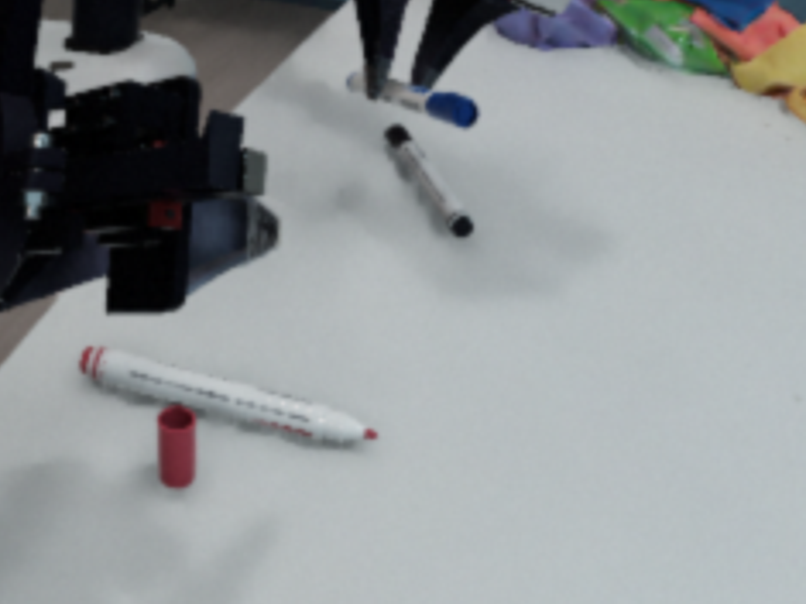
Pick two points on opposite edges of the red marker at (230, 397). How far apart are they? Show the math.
True size ≈ 13.3 cm
Endpoints: (83, 359), (376, 436)
Apparent size = √((376 - 83)² + (436 - 359)²) = 303 px
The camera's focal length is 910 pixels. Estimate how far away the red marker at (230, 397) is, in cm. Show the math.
Depth = focal length × true size / apparent size = 910 × 13.3 / 303 = 39.9 cm
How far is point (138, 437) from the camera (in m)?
0.362
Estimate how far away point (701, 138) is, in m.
0.798
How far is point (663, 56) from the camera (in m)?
0.933
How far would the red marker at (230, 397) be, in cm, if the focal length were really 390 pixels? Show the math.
Depth = focal length × true size / apparent size = 390 × 13.3 / 303 = 17.1 cm
